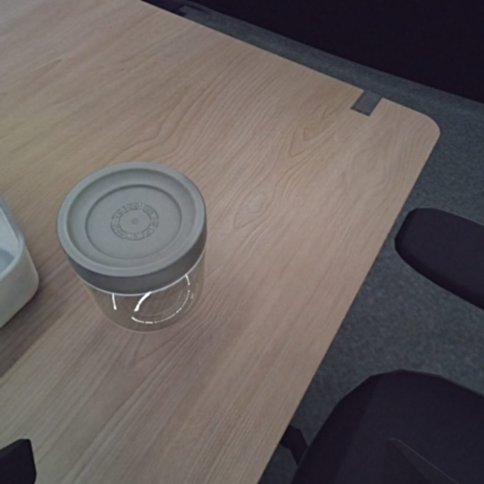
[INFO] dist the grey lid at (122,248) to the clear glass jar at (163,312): 48 millimetres
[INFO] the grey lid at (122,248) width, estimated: 77 millimetres
